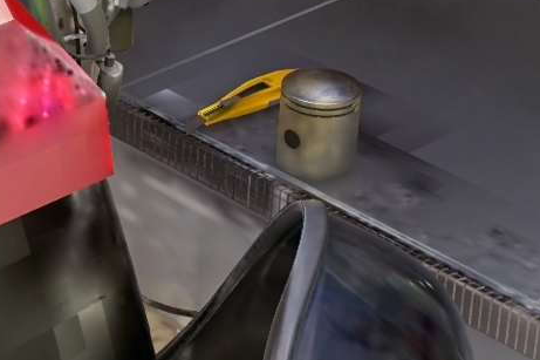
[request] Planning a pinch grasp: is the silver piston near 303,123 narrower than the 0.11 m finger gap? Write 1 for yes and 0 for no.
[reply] 1
